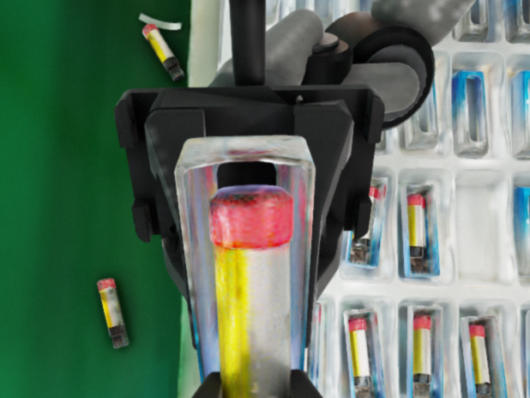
Q1. Lateral offset, tool tip to the plastic case @ [526, 268]?
[A] 23.0 cm to the left [B] 23.0 cm to the right
A1. [B]

Q2. How far does the TCP still need to travel forward to reach the level of the plastic case @ [526, 268]?
[A] 27.1 cm [B] 45.3 cm [C] 16.2 cm [D] 75.7 cm
A2. [A]

